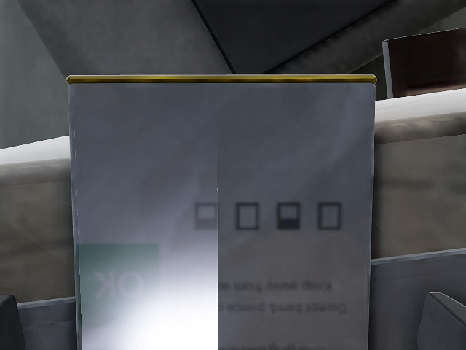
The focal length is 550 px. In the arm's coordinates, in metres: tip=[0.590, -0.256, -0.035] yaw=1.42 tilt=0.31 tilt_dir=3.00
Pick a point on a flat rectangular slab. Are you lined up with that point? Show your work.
Flat rectangular slab: at (150, 171)
Where the gripper would land: (222, 301)
Error right in the image ≈ -0.016 m
Error up in the image ≈ 0.030 m
Image right, in the arm's axes = (cos(yaw), sin(yaw)) = (cos(1.42), sin(1.42)) = (0.150, 0.989)
Image up, in the arm's axes = (-sin(yaw), cos(yaw)) = (-0.989, 0.150)
Move = error right × image right + error up × image up = -0.016 × (0.150, 0.989) + 0.030 × (-0.989, 0.150) = (-0.032, -0.011) m
Goal = tip + move = (0.590, -0.256) + (-0.032, -0.011) = (0.558, -0.267) m
Length of the move = √((-0.032)² + (-0.011)²) = 0.034 m
Lined up (within 0.02 m)? 0.034 ≥ 0.02, so no
